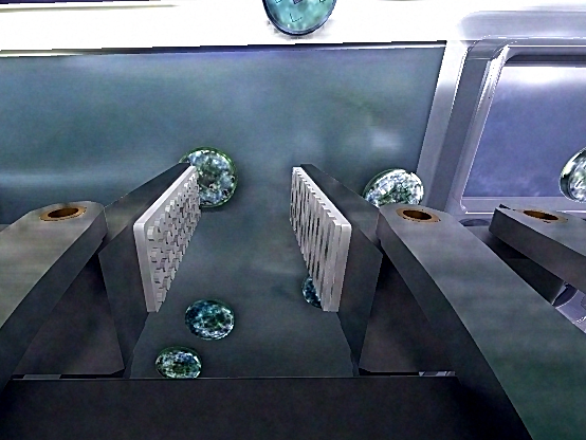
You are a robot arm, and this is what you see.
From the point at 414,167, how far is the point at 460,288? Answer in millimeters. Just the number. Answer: 120
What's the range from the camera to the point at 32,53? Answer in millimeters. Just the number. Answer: 86
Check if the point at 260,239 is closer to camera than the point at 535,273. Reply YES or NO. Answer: NO.
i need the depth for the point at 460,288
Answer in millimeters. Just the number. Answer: 28
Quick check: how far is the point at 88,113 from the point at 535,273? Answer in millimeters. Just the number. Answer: 147
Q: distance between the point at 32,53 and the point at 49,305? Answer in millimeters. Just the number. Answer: 128
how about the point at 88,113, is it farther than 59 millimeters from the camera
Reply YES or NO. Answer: YES.
